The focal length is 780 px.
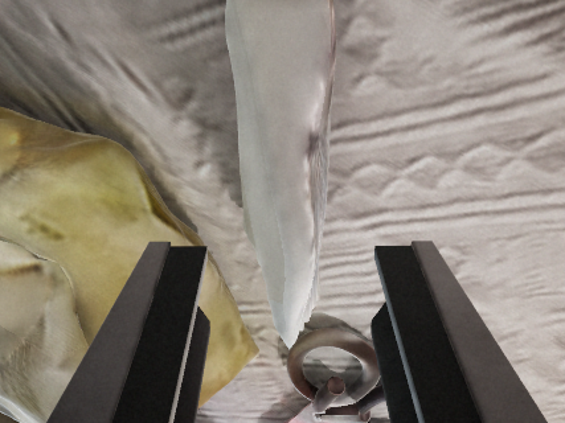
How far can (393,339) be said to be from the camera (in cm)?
15.0

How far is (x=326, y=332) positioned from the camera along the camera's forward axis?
10.91 inches

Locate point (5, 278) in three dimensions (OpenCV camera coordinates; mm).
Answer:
(-92, 22, 259)

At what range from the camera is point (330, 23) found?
0.584 feet

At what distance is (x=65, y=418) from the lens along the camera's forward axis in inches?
4.06

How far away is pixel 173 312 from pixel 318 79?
0.07 meters

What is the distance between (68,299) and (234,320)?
0.06 metres

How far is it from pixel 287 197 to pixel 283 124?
0.058 ft

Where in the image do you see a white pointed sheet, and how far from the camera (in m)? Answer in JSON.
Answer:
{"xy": [283, 197], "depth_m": 0.190}

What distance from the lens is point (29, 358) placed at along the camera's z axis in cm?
26.8

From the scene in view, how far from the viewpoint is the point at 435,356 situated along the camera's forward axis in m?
0.12

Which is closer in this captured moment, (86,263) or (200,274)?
(200,274)

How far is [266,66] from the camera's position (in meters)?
0.18

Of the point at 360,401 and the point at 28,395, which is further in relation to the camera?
the point at 360,401

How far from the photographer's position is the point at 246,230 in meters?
0.25

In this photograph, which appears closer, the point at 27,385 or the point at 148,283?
the point at 148,283

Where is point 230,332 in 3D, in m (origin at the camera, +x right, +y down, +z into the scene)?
(-0.019, 0.044, 0.287)

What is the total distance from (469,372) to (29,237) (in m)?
0.17
